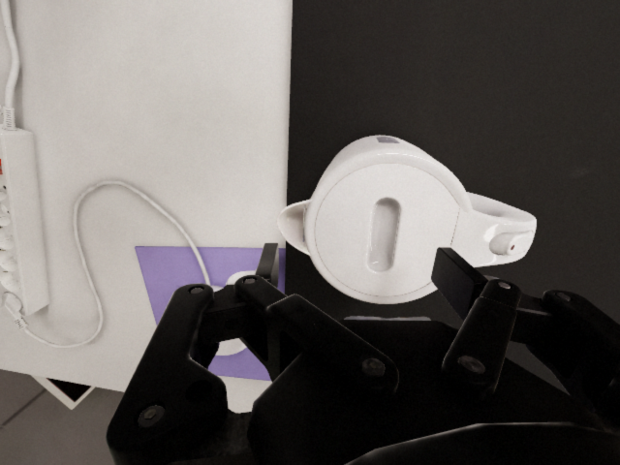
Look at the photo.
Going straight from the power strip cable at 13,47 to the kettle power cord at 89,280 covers 34.8 centimetres.
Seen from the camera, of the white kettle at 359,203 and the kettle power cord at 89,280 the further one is the kettle power cord.
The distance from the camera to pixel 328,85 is 32.7 centimetres.
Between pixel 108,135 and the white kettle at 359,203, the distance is 39.8 centimetres.
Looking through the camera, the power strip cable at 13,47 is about 37.6 centimetres away.
